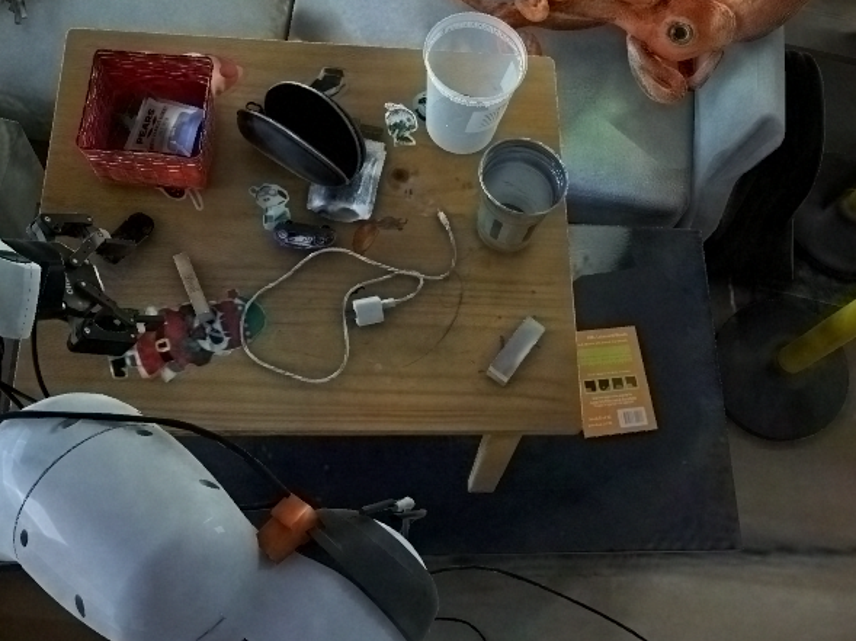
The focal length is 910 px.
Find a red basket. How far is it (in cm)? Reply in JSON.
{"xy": [159, 69], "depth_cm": 103.7}
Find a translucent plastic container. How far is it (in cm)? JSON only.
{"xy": [474, 79], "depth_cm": 112.9}
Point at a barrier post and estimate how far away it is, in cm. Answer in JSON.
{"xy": [757, 349], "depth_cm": 208.3}
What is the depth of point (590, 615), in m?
1.87
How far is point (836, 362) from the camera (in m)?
2.12
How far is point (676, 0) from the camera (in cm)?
171.4
